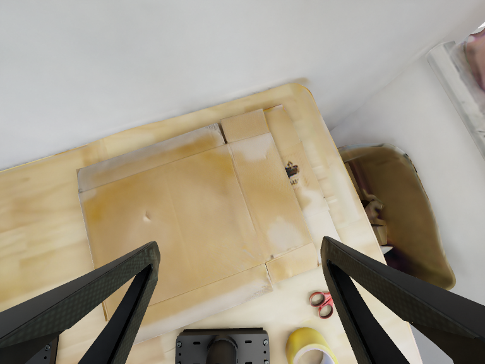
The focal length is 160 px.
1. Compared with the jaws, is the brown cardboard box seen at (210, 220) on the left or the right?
Left
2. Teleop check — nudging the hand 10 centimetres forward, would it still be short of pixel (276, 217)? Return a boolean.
True
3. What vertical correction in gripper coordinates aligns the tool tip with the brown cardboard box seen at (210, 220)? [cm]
Down: 14 centimetres
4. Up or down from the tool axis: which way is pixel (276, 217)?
Down
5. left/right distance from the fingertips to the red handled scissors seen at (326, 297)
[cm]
Right: 20 centimetres
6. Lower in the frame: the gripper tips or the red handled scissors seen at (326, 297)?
The red handled scissors seen at (326, 297)
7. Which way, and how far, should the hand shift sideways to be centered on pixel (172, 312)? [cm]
Left: 14 centimetres
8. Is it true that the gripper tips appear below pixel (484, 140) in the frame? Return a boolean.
True
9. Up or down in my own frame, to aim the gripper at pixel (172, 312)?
Down
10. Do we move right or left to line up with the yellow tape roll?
Right
